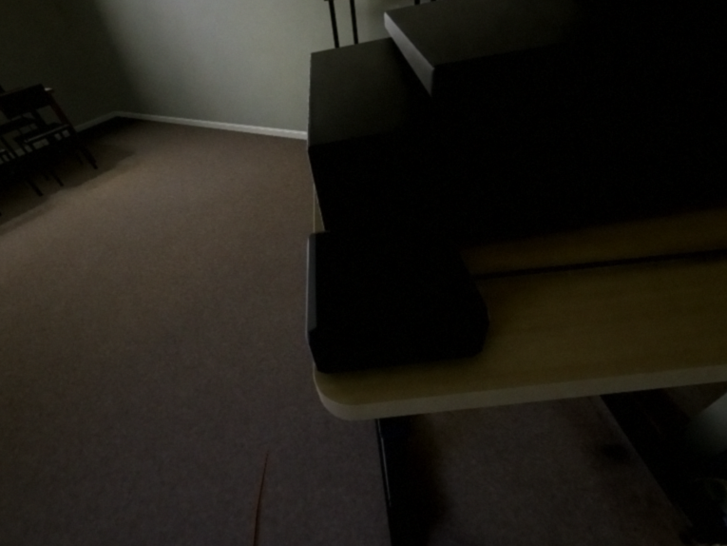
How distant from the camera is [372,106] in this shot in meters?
0.283

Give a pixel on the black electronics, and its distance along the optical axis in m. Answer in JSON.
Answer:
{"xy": [461, 64], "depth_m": 0.235}

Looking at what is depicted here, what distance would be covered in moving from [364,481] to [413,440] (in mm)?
211

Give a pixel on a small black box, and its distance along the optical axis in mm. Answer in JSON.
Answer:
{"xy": [366, 298], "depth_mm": 210}

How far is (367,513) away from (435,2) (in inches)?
48.88

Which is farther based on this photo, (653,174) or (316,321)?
(653,174)

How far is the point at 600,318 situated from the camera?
243mm

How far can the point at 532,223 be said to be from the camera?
306mm

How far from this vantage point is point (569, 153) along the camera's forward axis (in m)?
0.265

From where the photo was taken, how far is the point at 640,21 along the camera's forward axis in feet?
0.813

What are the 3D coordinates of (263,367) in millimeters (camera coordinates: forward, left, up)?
(1421, 443, -406)

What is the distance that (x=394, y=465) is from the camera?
29.33 inches

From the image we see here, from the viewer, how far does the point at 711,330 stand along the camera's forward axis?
23.2 cm

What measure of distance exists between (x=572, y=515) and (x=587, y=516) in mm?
38

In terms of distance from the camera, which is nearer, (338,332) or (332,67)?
(338,332)

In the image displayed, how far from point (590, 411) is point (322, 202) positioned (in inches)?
52.50

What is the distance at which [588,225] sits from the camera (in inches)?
12.41

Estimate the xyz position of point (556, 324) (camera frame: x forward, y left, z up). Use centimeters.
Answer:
(24.2, -12.8, -3.4)

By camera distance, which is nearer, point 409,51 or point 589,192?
point 589,192
